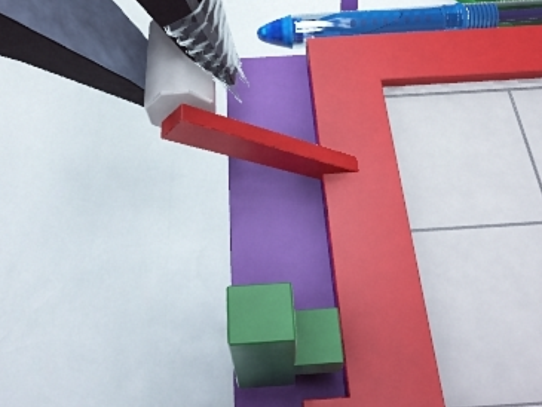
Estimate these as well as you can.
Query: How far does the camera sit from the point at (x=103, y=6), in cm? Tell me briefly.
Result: About 16 cm from the camera.
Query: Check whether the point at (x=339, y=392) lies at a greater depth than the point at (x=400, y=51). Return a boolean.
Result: false
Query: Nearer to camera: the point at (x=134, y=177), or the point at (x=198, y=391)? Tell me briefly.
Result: The point at (x=198, y=391) is closer to the camera.
